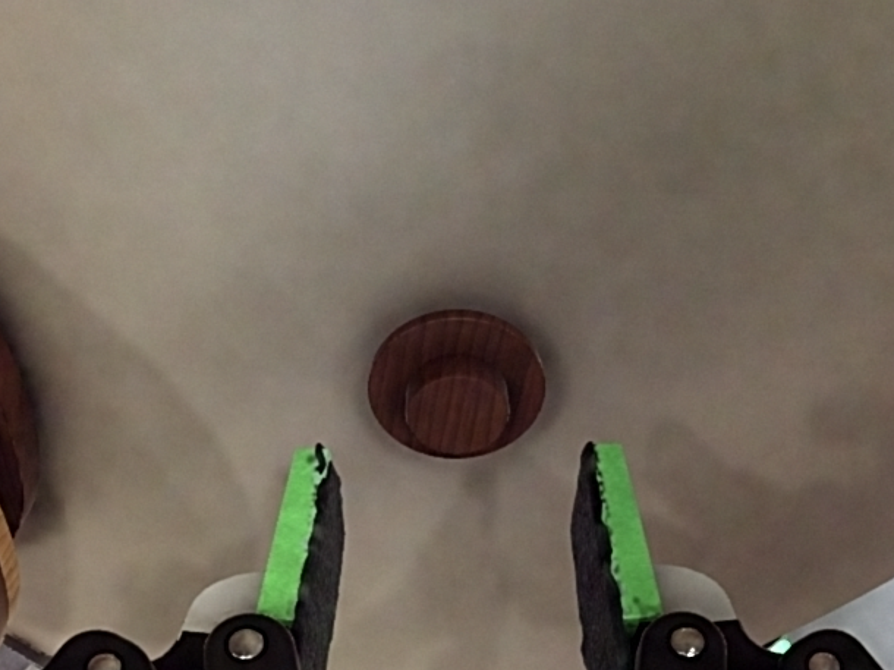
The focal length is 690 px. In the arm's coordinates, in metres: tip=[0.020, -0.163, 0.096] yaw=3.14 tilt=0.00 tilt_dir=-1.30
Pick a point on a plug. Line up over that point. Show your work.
Plug: at (491, 381)
Where the gripper would land: (462, 412)
Gap right in the image: about 0.006 m
Gap up in the image: about 0.007 m
Image right, in the arm's axes = (cos(yaw), sin(yaw)) = (cos(3.14), sin(3.14)) = (-1.000, 0.002)
Image up, in the arm's axes = (-sin(yaw), cos(yaw)) = (-0.002, -1.000)
Move = gap right * image right + gap up * image up = 0.006 * (-1.000, 0.002) + 0.007 * (-0.002, -1.000) = (-0.006, -0.007) m
Target = tip + move = (0.020, -0.163) + (-0.006, -0.007) = (0.014, -0.170) m
Distance to move = sqrt((-0.006)^2 + (-0.007)^2) = 0.009 m
Lined up before the move (within 0.02 m)? 0.009 < 0.02, so yes
